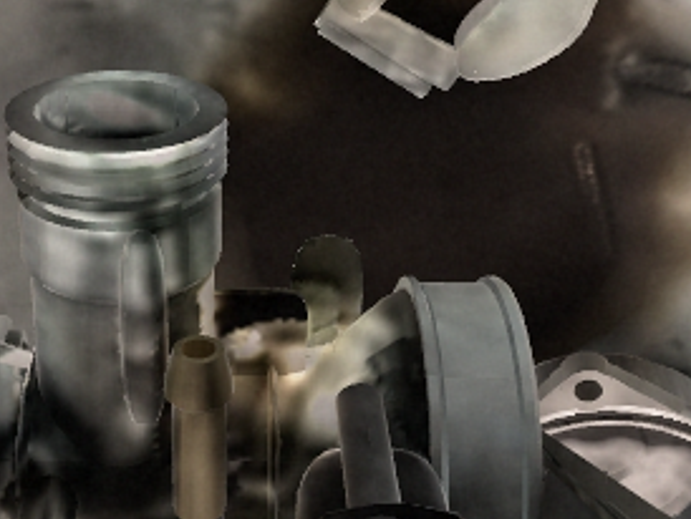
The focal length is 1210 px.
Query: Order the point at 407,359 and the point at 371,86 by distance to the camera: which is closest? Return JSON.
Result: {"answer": "point at 407,359"}
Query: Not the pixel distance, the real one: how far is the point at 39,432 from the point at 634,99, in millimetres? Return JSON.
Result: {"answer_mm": 107}
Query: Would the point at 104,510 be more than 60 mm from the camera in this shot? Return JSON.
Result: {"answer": true}
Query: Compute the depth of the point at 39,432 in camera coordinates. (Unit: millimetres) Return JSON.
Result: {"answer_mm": 135}
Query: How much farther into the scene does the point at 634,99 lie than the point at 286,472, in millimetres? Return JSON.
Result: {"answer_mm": 54}
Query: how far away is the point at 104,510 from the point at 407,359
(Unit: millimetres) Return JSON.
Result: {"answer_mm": 38}
